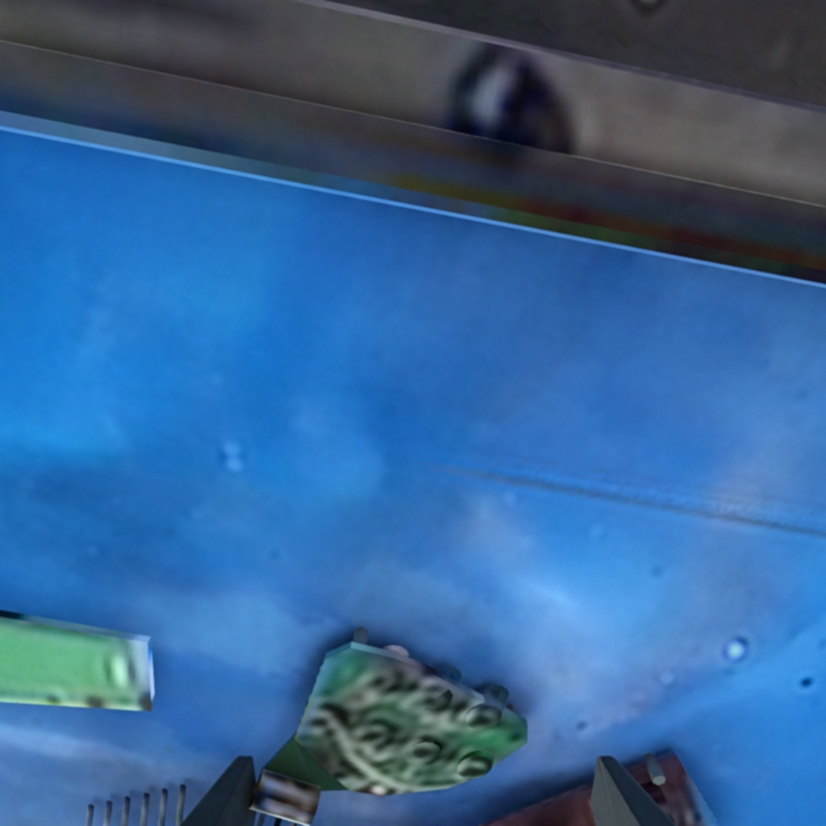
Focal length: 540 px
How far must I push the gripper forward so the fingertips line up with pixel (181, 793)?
0.8 centimeters
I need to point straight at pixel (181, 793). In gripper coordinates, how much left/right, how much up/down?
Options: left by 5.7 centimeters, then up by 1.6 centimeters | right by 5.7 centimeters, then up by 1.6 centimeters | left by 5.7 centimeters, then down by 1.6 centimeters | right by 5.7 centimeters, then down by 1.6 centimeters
left by 5.7 centimeters, then down by 1.6 centimeters
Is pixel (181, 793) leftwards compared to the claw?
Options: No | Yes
Yes
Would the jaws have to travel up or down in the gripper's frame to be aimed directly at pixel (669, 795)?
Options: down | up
down
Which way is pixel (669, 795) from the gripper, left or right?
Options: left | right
right
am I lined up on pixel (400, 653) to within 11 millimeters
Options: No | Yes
No
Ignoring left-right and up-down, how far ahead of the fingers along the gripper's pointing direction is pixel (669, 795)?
0.7 centimeters
